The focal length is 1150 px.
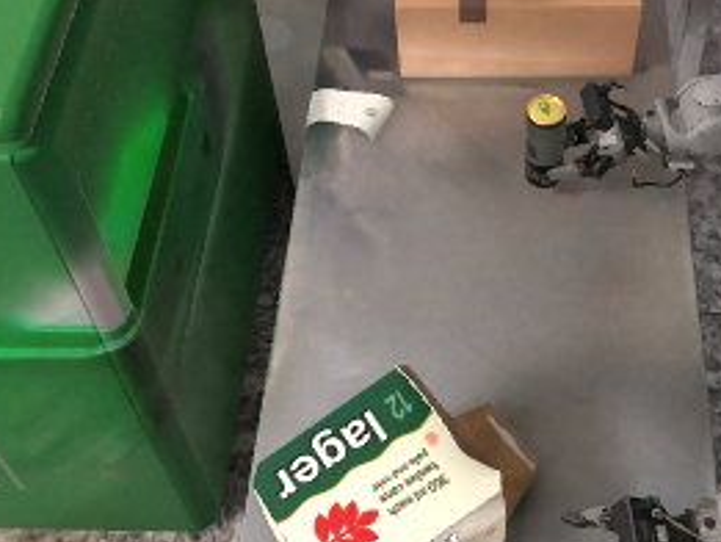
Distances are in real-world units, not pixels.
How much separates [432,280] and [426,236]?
0.077 m

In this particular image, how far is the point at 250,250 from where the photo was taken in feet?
8.372

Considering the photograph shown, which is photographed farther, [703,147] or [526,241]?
[526,241]

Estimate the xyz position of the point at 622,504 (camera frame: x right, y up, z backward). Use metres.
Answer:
(0.272, -0.239, -1.197)

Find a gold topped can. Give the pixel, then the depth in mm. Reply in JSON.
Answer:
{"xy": [548, 114], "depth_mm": 1568}

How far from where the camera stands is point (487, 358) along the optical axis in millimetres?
1591

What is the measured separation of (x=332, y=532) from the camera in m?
1.300

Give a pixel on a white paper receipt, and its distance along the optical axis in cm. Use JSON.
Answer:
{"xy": [352, 103], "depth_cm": 183.0}

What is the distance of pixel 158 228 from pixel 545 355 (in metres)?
0.679

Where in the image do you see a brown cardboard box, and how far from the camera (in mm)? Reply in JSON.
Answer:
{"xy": [454, 26], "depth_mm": 1770}

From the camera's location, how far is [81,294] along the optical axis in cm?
165.0

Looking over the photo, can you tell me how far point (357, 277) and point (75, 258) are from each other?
1.260 ft

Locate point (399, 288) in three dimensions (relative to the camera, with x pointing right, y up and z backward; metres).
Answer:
(0.058, -0.024, -1.663)

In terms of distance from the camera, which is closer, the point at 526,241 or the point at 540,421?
the point at 540,421

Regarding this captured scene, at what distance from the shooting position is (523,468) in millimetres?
1478

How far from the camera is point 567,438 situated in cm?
151.8

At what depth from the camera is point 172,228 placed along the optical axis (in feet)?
6.396

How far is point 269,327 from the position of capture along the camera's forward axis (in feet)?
8.639

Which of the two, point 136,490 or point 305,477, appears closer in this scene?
point 305,477

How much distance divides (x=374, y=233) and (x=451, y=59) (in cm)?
33.3
